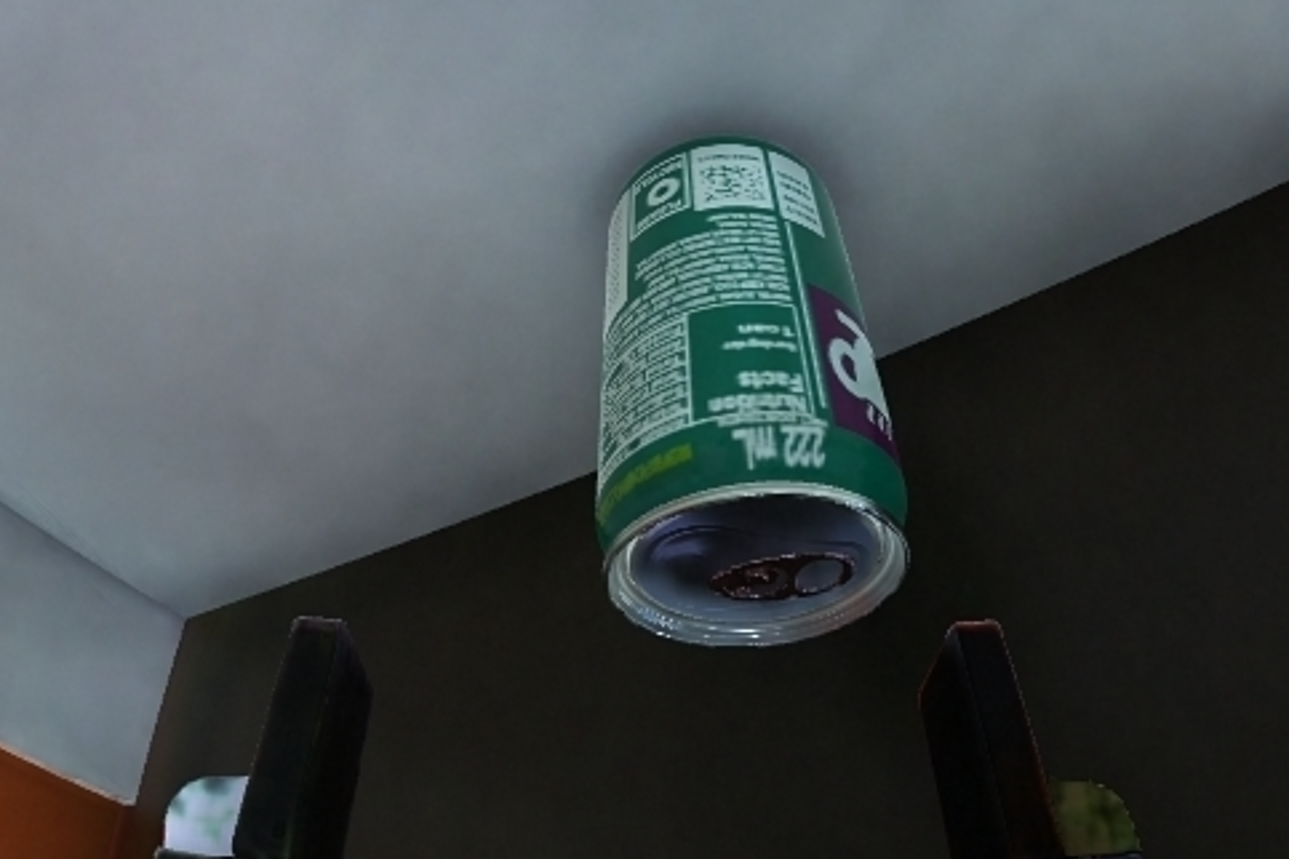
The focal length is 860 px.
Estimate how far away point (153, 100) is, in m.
0.189
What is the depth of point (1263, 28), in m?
0.166
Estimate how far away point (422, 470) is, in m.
0.295
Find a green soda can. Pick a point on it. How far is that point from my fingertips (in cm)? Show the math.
Where the fingertips would meet: at (646, 593), depth ≈ 12.8 cm
Green soda can: at (719, 230), depth ≈ 16.8 cm
Forward = object depth - fingertip depth = 16.8 - 12.8 = 4.0 cm
Right of the fingertips ≈ 1.5 cm
Down from the fingertips ≈ -6.1 cm
Total distance = √(forward² + right² + down²) = √(4.0² + 1.5² + (-6.1)²) = 7.4 cm
